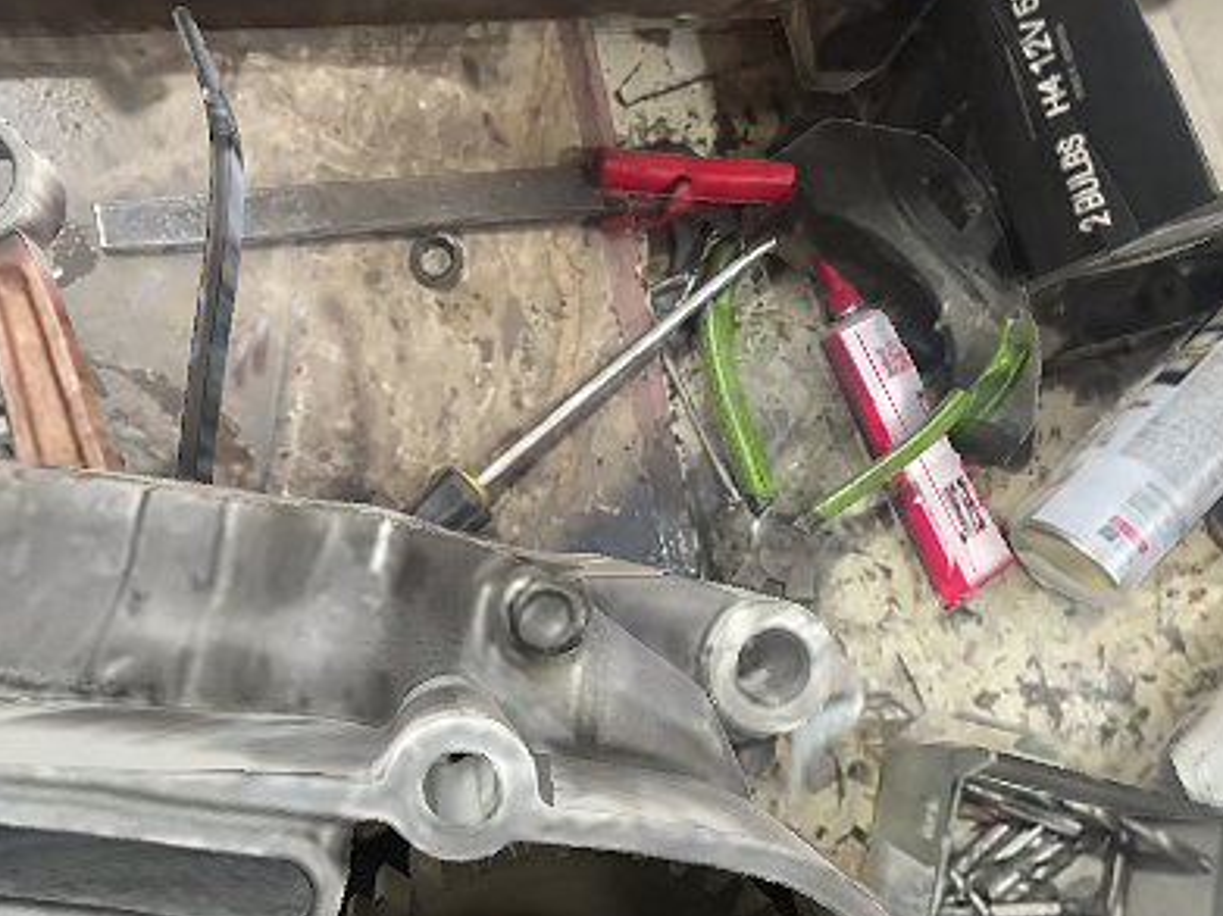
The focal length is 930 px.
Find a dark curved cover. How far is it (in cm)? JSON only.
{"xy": [930, 223], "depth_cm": 29.9}
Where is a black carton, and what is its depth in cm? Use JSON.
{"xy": [1187, 39], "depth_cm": 33.1}
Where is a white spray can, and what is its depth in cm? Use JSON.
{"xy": [1155, 483], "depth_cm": 30.7}
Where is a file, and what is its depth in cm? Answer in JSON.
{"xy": [383, 204], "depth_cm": 29.1}
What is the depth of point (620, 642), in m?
0.109
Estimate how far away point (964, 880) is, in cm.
31.9
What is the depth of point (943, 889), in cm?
31.8
